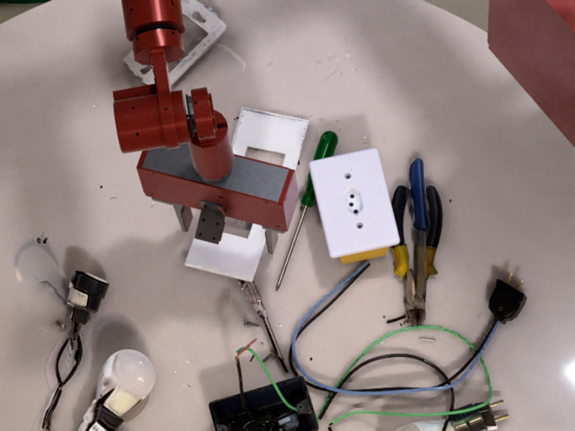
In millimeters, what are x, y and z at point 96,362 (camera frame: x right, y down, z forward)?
(-213, 164, 2490)

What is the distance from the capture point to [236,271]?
249.9 centimetres

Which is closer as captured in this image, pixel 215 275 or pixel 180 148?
pixel 180 148

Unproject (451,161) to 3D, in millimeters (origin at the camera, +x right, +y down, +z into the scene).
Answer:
(187, -62, 2562)

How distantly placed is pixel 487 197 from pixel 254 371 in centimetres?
33.3

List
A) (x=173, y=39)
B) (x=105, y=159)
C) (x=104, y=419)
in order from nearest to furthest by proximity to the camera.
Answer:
1. (x=173, y=39)
2. (x=104, y=419)
3. (x=105, y=159)

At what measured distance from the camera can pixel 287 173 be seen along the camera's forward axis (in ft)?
7.699

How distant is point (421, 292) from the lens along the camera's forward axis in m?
2.475

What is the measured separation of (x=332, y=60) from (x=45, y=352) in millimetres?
482

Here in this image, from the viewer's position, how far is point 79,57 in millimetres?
2646

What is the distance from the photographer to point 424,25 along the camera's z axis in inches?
103.72

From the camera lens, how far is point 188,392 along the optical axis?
2469 mm

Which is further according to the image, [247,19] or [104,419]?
[247,19]

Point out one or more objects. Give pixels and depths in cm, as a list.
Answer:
- black open junction box (233, 414): 244.7 cm
- white wall socket (364, 214): 247.9 cm
- black lamp socket (92, 297): 248.6 cm

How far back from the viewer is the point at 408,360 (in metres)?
2.468

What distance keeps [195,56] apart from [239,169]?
11.71 inches

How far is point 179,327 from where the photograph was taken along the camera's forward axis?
8.204ft

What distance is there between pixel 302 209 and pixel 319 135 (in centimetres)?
10.1
